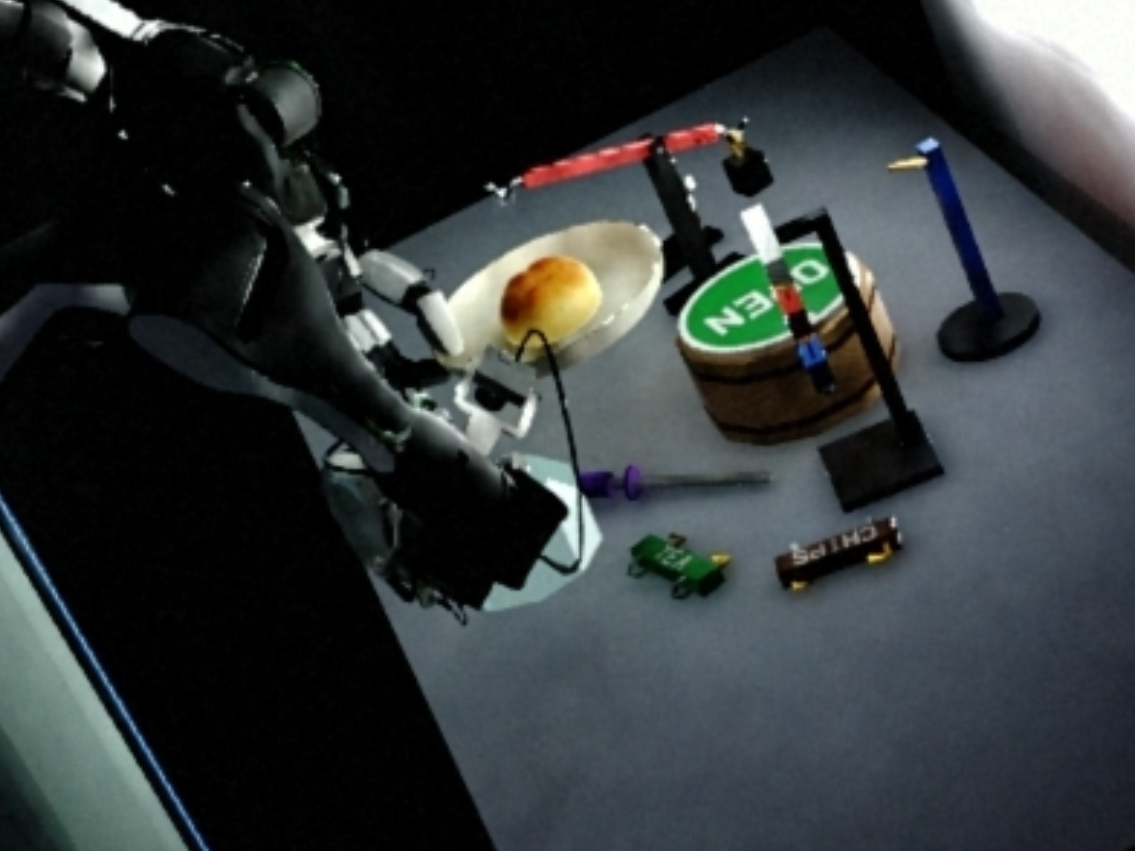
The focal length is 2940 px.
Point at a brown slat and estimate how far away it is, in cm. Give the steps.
Location: (875, 545)
Edge pixels: (776, 572), (897, 531)
Apparent span = sqrt((897 - 776)^2 + (572 - 531)^2) = 128 px
Physical span: about 8.6 cm
Distance from the camera = focal length * physical span / apparent span = 2940 * 8.6 / 128 = 197.5 cm
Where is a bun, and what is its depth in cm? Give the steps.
Location: (542, 299)
Edge pixels: (504, 329), (590, 272)
Apparent span = sqrt((590 - 504)^2 + (329 - 272)^2) = 103 px
Physical span: about 7.9 cm
Distance from the camera = focal length * physical span / apparent span = 2940 * 7.9 / 103 = 225.5 cm
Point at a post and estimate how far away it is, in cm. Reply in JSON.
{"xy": [994, 331], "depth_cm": 213.4}
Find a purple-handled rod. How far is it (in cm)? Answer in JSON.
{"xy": [597, 481], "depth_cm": 217.0}
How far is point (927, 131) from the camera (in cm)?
245.5
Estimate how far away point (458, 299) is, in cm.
234.6
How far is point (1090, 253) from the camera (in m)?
2.186
